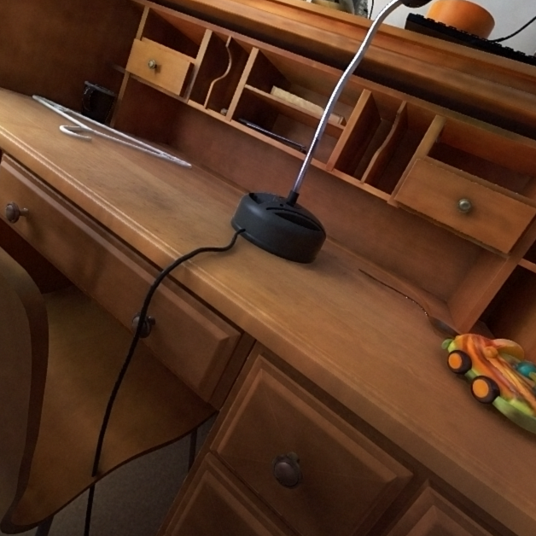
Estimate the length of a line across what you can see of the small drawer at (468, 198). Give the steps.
Actual span: about 8.2 cm
Opposite edges: (454, 228), (476, 183)
Apparent span = sqrt((476 - 454)^2 + (228 - 183)^2) = 50 px
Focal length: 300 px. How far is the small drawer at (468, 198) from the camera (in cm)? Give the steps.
Distance = focal length * actual span / apparent span = 300 * 8.2 / 50 = 49.2 cm
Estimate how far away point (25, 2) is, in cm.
66.8
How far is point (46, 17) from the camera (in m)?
0.709
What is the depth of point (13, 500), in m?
0.280
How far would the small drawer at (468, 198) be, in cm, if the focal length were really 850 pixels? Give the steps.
Distance = focal length * actual span / apparent span = 850 * 8.2 / 50 = 139.4 cm
